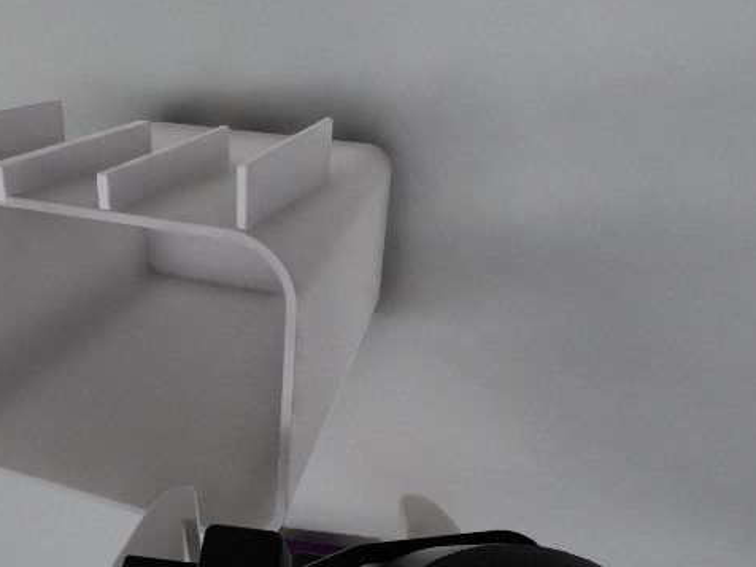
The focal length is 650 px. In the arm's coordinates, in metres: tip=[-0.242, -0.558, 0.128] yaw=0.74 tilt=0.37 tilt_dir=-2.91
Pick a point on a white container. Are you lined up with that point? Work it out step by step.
White container: pixel (77, 318)
Where the gripper would land: (418, 262)
Gap right in the picture ≈ -0.094 m
Gap up in the picture ≈ -0.013 m
Picture right, in the arm's axes = (cos(yaw), sin(yaw)) = (cos(0.74), sin(0.74)) = (0.738, 0.674)
Picture up, in the arm's axes = (-sin(yaw), cos(yaw)) = (-0.674, 0.738)
Move = gap right · picture right + gap up · picture up = -0.094 · (0.738, 0.674) + (-0.013) · (-0.674, 0.738) = (-0.061, -0.073) m
Goal = tip + move = (-0.242, -0.558) + (-0.061, -0.073) = (-0.303, -0.631) m
Length of the move = √((-0.061)² + (-0.073)²) = 0.095 m
Lined up (within 0.02 m)? 0.095 ≥ 0.02, so no
